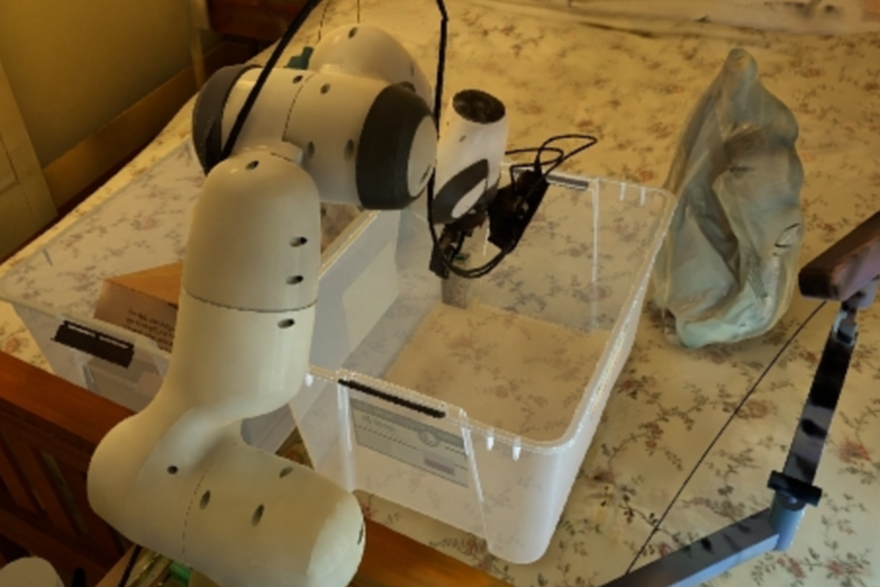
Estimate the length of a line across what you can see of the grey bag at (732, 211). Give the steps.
Real size ≈ 41.8 cm
Edge pixels: (717, 341), (751, 54)
Size in the image = √((751 − 717)² + (341 − 54)²) = 289 px
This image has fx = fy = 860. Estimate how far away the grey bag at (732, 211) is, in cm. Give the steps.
Distance from the camera = focal length × real size ÷ size in the image = 860 × 41.8 ÷ 289 = 124.4 cm
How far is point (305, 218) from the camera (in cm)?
65.3
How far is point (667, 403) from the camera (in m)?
1.21
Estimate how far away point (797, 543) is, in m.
1.03
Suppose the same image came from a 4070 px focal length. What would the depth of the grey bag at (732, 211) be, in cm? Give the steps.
Distance from the camera = focal length × real size ÷ size in the image = 4070 × 41.8 ÷ 289 = 588.7 cm
